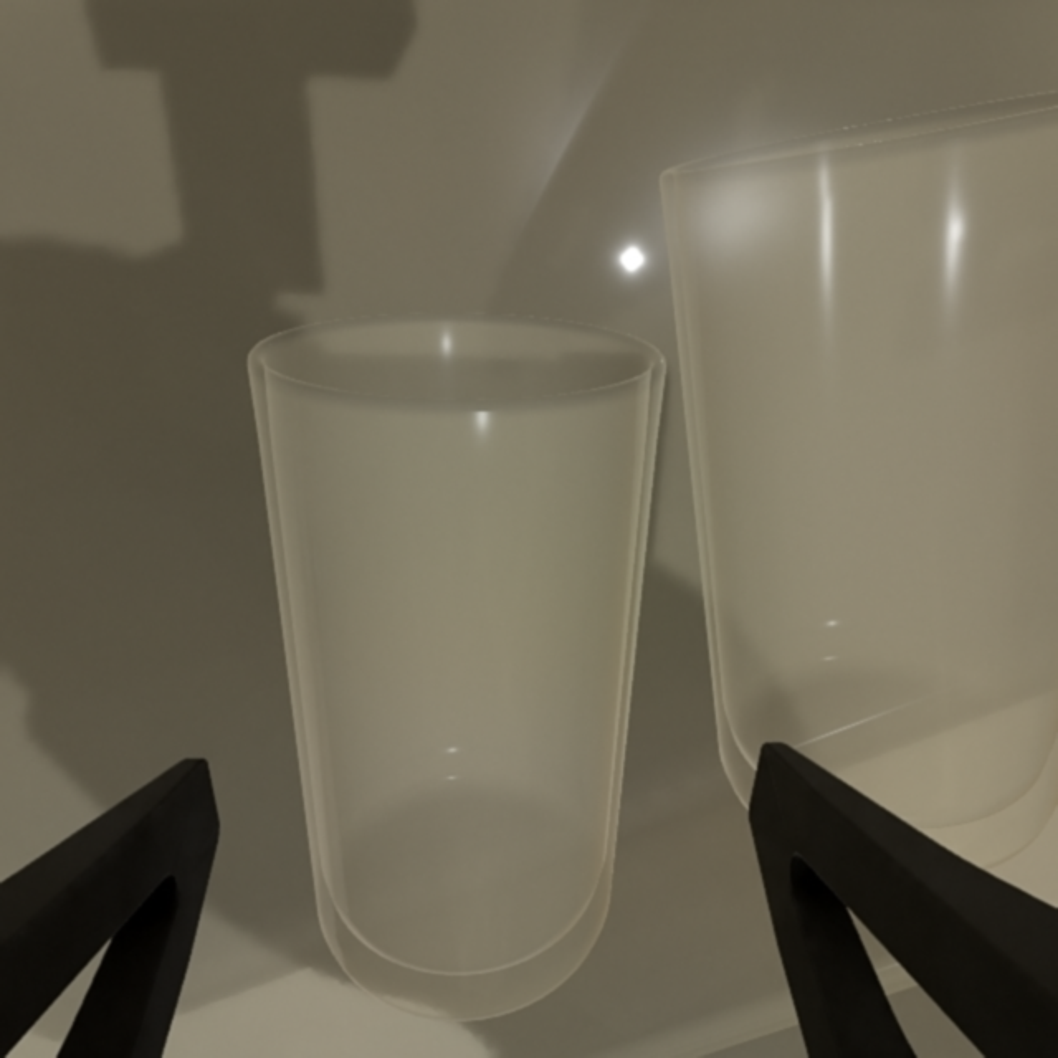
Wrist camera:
Q1. How wide must the gripper open to fit around the clear glass at (498, 723)?
A: 5.5 cm
B: 10.2 cm
A1. A

Q2. How long is the clear glass at (498, 723)?
A: 12.9 cm
B: 21.1 cm
A2. A

Q3. depth from camera for the clear glass at (498, 723)
A: 5.2 cm
B: 11.2 cm
A3. B

